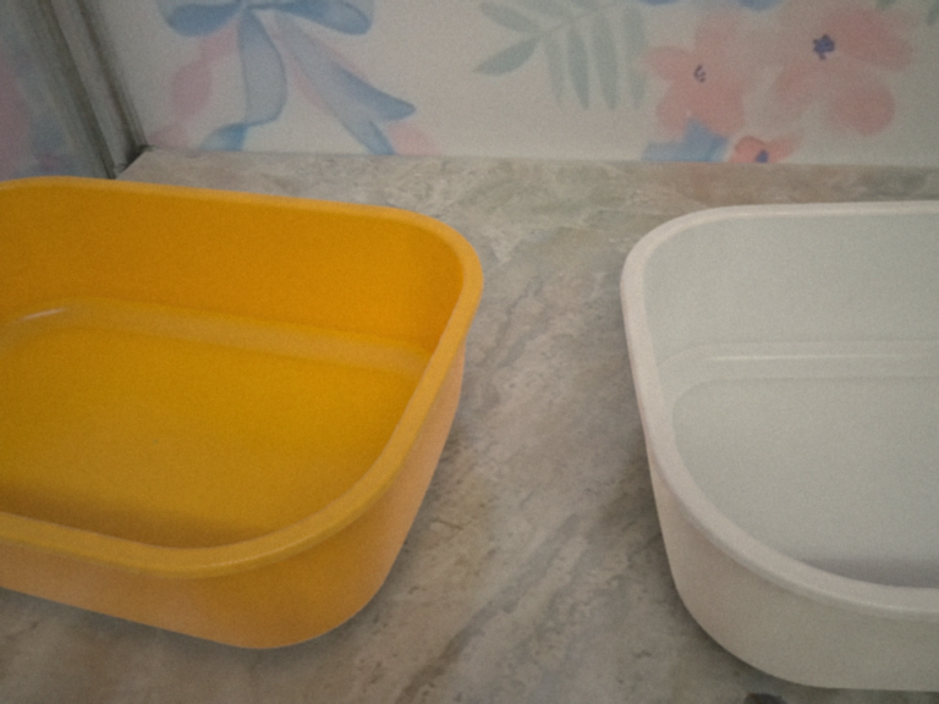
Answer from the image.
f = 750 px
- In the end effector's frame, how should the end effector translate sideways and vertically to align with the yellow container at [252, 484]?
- 74 millimeters to the left, then 75 millimeters down
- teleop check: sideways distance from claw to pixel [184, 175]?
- 167 millimeters to the left
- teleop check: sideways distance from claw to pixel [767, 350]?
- 125 millimeters to the right
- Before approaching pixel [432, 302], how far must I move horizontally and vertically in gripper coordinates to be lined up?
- 9 millimeters to the left, then 25 millimeters down
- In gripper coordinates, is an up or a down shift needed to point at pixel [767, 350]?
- down
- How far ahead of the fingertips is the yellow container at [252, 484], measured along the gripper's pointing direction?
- 160 millimeters
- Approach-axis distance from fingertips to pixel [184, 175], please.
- 410 millimeters
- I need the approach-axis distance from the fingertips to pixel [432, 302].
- 210 millimeters
